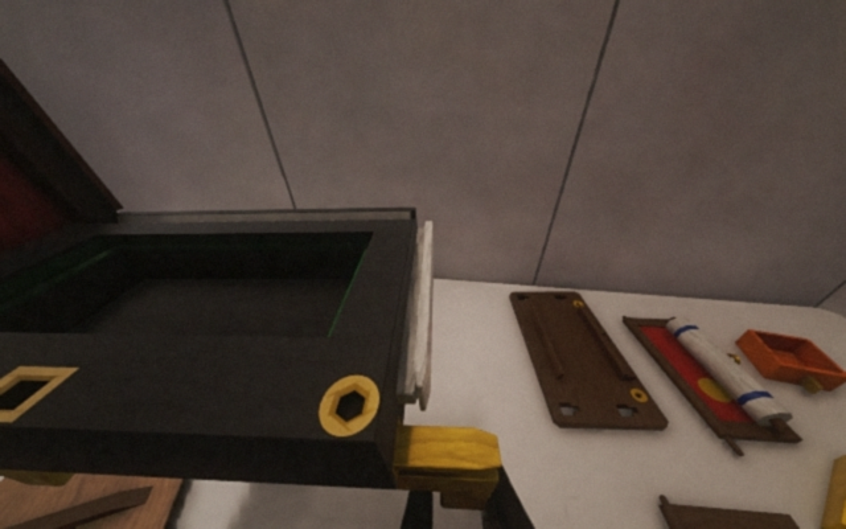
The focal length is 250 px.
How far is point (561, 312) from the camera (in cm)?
36.1
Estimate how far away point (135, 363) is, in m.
0.06
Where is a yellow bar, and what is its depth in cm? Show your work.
Location: (464, 448)
Opposite edges: (393, 464), (496, 470)
Apparent size = sqrt((496 - 393)**2 + (470 - 464)**2) = 103 px
Actual size ~ 2.7 cm
Depth = focal length * actual size / apparent size = 250 * 2.7 / 103 = 6.6 cm
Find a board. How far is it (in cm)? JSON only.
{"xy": [573, 377], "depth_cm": 28.1}
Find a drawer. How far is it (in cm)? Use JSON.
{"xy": [816, 373], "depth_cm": 26.0}
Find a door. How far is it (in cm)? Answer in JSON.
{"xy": [732, 415], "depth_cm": 24.6}
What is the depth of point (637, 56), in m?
0.25
